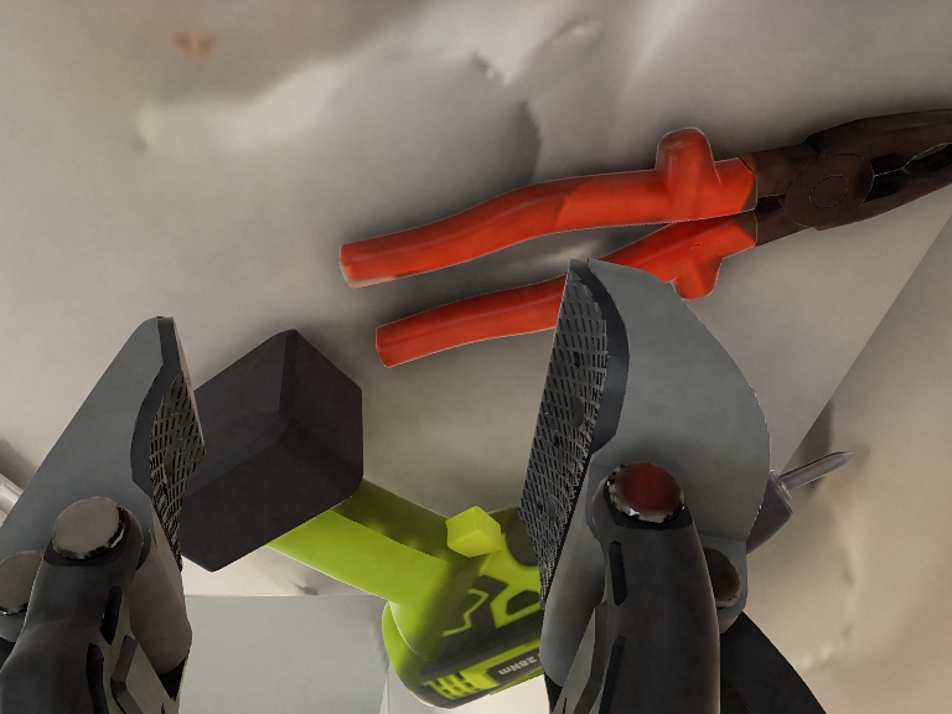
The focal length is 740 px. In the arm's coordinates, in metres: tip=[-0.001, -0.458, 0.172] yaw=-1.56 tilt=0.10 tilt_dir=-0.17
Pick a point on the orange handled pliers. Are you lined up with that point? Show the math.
Orange handled pliers: at (827, 193)
Going straight down, the gripper lands at: (362, 77)
Error right in the picture ≈ 0.147 m
Error up in the picture ≈ -0.036 m
Picture right, in the arm's axes = (cos(yaw), sin(yaw)) = (cos(-1.56), sin(-1.56)) = (0.011, -1.000)
Picture up, in the arm's axes = (-sin(yaw), cos(yaw)) = (1.000, 0.011)
Move = error right × picture right + error up × picture up = 0.147 × (0.011, -1.000) + (-0.036) × (1.000, 0.011) = (-0.034, -0.147) m
Goal = tip + move = (-0.001, -0.458) + (-0.034, -0.147) = (-0.035, -0.605) m
Length of the move = √((-0.034)² + (-0.147)²) = 0.151 m
Lined up (within 0.02 m)? 0.151 ≥ 0.02, so no
